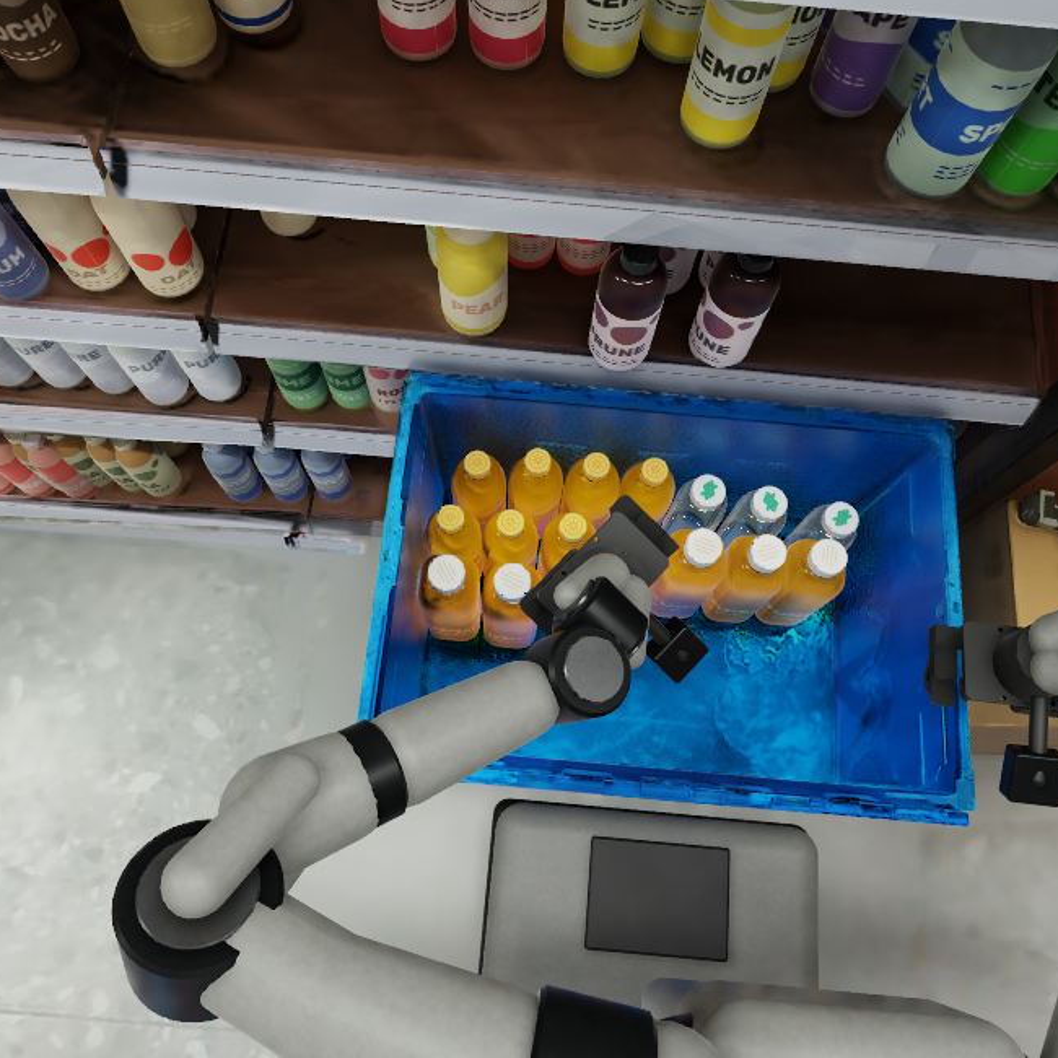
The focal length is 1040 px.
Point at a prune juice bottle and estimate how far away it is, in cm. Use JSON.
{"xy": [624, 285], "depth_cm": 95.2}
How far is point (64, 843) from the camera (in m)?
1.65
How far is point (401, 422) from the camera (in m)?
1.10
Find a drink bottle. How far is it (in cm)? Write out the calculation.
Position in the image: (933, 170)
Edges: (926, 75), (1007, 124)
Apparent size = sqrt((1007 - 926)**2 + (124 - 75)**2) = 95 px
Actual size ~ 6.7 cm
Distance from the camera = focal length * actual size / apparent size = 1040 * 6.7 / 95 = 73.3 cm
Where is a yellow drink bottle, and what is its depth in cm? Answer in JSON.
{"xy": [474, 293], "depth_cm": 102.2}
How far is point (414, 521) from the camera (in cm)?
113.1
